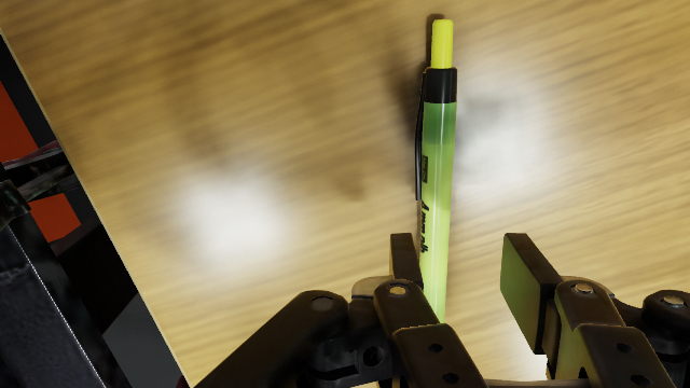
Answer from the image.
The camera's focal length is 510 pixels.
Prompt: How far above or below the gripper's pointing line is the point at x=33, y=330 in the wrist camera image? (Unit: cm)
Response: down 6.7

Prompt: The green highlighter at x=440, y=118 — how far ahead of the fingertips along the approach axis? (Unit: cm)
Response: 4.3

Prompt: How far off is the point at x=80, y=331 from the hand's fingertips? (Unit: cm)
Response: 19.2

Prompt: How much should the claw move across and up or down to aim at the green highlighter? (Unit: cm)
Response: left 0.1 / up 3.9

Prompt: How much should the claw move across and up or down to aim at the point at x=304, y=38? (Unit: cm)
Response: left 5.5 / up 6.9

Prompt: How far is the point at x=33, y=330 from me, looking through this camera? (Unit: cm)
Response: 24.7

Prompt: How far left or right should I steer the arm to line up with the point at x=33, y=330? (Unit: cm)
Response: left 19.0

